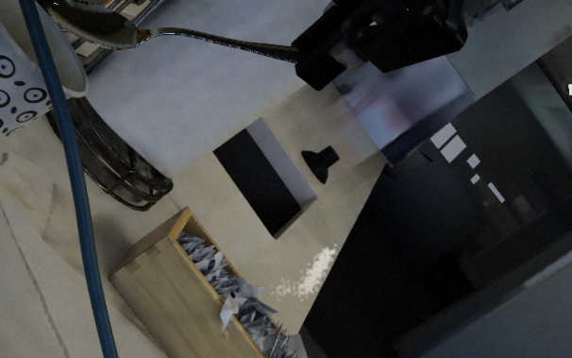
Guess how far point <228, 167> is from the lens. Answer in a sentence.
Its depth is about 176.3 centimeters.
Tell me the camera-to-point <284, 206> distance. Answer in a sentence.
It's 175.4 centimeters away.
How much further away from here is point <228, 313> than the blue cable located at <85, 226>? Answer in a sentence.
That's about 17.2 centimeters.
